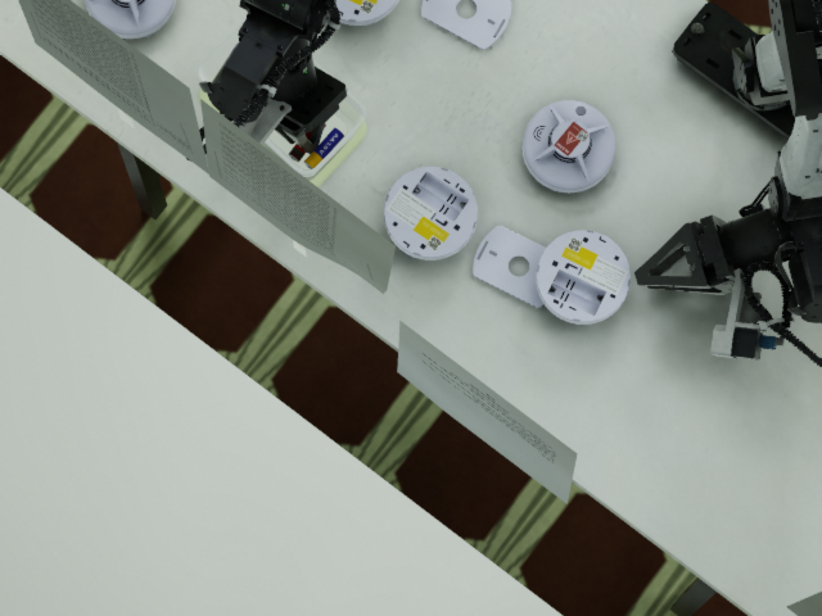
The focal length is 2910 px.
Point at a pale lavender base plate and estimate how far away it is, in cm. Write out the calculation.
Pixel: (489, 267)
Endpoints: (503, 291), (529, 239)
Apparent size = √((529 - 503)² + (291 - 239)²) = 58 px
True size ≈ 6.1 cm
Distance = focal length · true size / apparent size = 2910 · 6.1 / 58 = 306.1 cm
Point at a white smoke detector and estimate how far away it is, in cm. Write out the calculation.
Pixel: (591, 282)
Endpoints: (540, 256), (625, 298)
Apparent size = √((625 - 540)² + (298 - 256)²) = 95 px
True size ≈ 9.7 cm
Distance = focal length · true size / apparent size = 2910 · 9.7 / 95 = 297.1 cm
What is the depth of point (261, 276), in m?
3.788
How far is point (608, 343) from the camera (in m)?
3.016
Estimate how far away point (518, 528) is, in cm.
372.5
